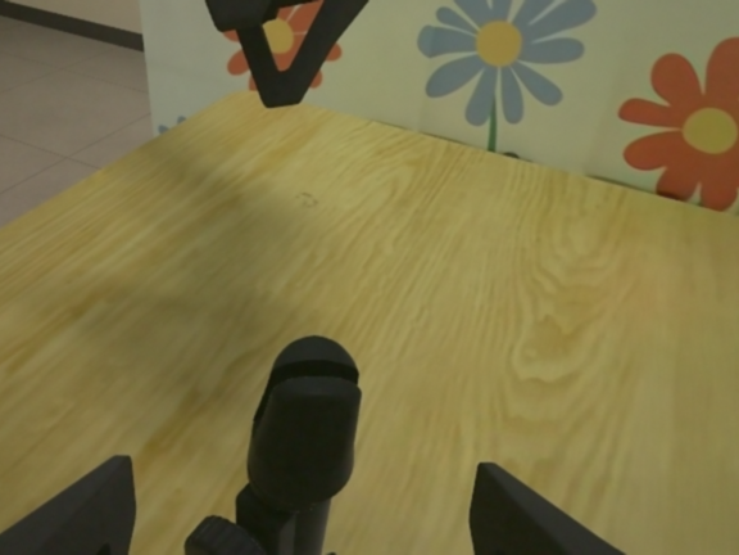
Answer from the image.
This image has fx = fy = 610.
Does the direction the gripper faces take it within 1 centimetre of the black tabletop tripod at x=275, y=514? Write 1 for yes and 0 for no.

0

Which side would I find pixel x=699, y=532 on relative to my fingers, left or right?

right

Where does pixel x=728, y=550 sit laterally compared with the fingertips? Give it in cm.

21.3 to the right

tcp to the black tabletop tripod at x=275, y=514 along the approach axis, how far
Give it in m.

0.016

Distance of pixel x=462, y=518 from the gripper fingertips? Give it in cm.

23.3

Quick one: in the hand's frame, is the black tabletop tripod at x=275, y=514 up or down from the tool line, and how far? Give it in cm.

2.2 down

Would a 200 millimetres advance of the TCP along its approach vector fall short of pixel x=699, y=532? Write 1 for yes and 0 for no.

0

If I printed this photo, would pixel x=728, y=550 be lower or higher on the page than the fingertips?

lower

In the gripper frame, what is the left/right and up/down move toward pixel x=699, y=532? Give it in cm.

20.3 to the right and 16.8 down

